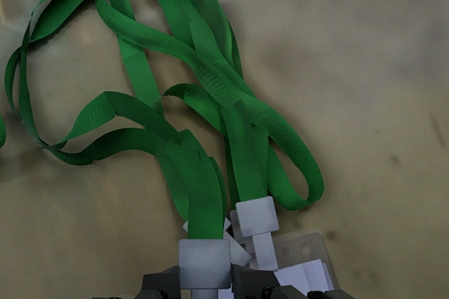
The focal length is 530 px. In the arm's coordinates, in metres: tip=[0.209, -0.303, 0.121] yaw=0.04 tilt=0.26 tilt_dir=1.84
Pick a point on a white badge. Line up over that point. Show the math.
White badge: at (254, 222)
Spot straight below the gripper: (205, 262)
Gap right in the image: about 0.028 m
Gap up in the image: about 0.020 m
Image right, in the arm's axes = (cos(yaw), sin(yaw)) = (cos(0.04), sin(0.04)) = (0.999, 0.040)
Image up, in the arm's axes = (-sin(yaw), cos(yaw)) = (-0.040, 0.999)
Move = gap right * image right + gap up * image up = 0.028 * (0.999, 0.040) + 0.020 * (-0.040, 0.999) = (0.027, 0.021) m
Target = tip + move = (0.209, -0.303) + (0.027, 0.021) = (0.236, -0.282) m
Length of the move = sqrt(0.027^2 + 0.021^2) = 0.034 m
Lined up before the move (within 0.02 m)? 0.034 >= 0.02, so no
